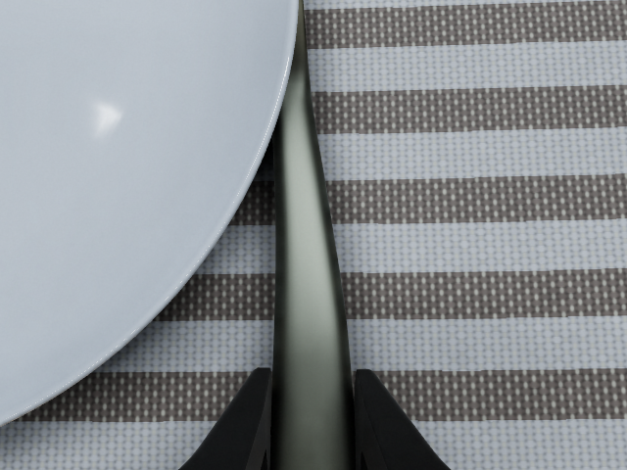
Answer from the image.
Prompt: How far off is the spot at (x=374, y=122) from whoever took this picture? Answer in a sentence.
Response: In camera coordinates, the spot at (x=374, y=122) has a depth of 140 mm.

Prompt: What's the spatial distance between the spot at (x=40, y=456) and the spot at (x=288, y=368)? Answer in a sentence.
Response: The actual distance between the spot at (x=40, y=456) and the spot at (x=288, y=368) is close to 66 mm.

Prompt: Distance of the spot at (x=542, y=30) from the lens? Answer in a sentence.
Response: In this image, the depth of the spot at (x=542, y=30) is roughly 144 mm.

